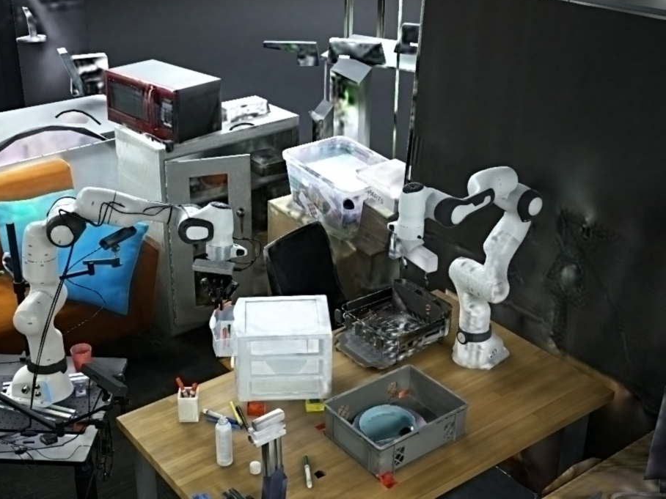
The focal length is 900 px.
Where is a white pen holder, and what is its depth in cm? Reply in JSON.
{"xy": [191, 409], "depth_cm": 303.5}
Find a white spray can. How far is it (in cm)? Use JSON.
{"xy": [222, 432], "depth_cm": 279.2}
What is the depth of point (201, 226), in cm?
282.6
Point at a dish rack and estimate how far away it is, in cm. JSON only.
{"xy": [392, 333], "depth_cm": 352.5}
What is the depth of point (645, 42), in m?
2.85
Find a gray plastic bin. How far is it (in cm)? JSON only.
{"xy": [444, 430], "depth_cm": 300.5}
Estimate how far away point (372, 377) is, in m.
3.29
